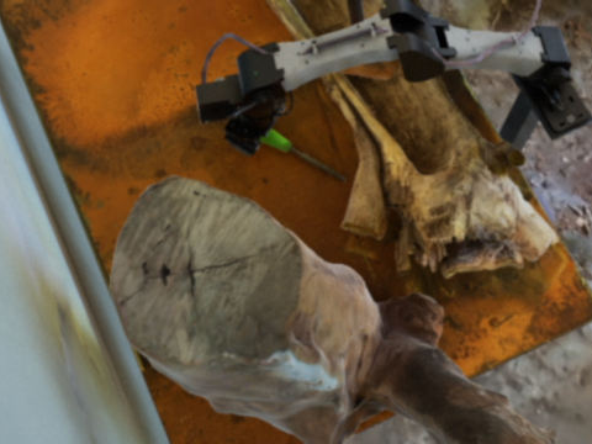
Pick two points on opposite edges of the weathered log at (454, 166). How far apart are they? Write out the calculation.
Actual size ≈ 27.4 cm
Edges: (354, 181), (524, 156)
Apparent size = sqrt((524 - 354)^2 + (181 - 156)^2) = 172 px
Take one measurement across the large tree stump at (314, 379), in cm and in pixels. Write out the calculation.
Actual size ≈ 24.6 cm
Edges: (286, 432), (365, 286)
Apparent size = sqrt((365 - 286)^2 + (432 - 286)^2) = 166 px
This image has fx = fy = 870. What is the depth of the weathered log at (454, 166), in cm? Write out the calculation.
Distance = focal length * actual size / apparent size = 870 * 27.4 / 172 = 138.6 cm
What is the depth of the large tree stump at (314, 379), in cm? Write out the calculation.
Distance = focal length * actual size / apparent size = 870 * 24.6 / 166 = 128.9 cm
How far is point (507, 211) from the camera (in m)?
1.384
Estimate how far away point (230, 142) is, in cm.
153.3
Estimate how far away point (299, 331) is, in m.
1.114
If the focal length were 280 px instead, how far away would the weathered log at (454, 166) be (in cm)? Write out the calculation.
Distance = focal length * actual size / apparent size = 280 * 27.4 / 172 = 44.6 cm
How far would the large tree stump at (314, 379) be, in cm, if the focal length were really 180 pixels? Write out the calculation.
Distance = focal length * actual size / apparent size = 180 * 24.6 / 166 = 26.7 cm
